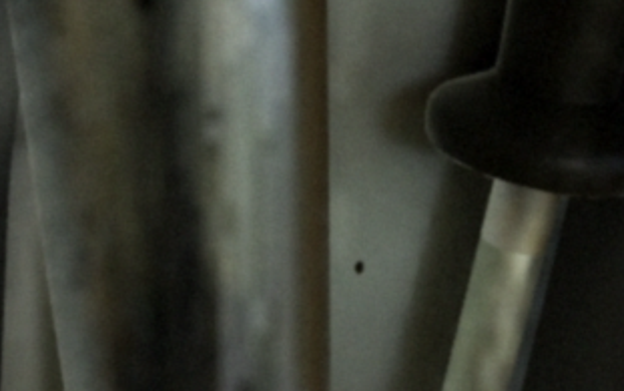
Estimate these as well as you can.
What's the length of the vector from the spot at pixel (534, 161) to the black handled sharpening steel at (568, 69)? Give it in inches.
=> The vector from the spot at pixel (534, 161) to the black handled sharpening steel at (568, 69) has a length of 0.5 in.
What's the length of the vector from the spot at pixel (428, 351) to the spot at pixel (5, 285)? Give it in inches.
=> The vector from the spot at pixel (428, 351) to the spot at pixel (5, 285) has a length of 2.7 in.
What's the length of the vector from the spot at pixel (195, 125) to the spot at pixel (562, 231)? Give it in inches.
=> The vector from the spot at pixel (195, 125) to the spot at pixel (562, 231) has a length of 5.3 in.
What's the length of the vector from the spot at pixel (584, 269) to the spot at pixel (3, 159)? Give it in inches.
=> The vector from the spot at pixel (584, 269) to the spot at pixel (3, 159) has a length of 3.5 in.
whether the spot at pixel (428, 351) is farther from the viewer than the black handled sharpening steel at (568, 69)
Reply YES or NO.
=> YES
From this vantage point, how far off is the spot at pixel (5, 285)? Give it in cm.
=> Measured from the camera, the spot at pixel (5, 285) is 19.2 cm away.
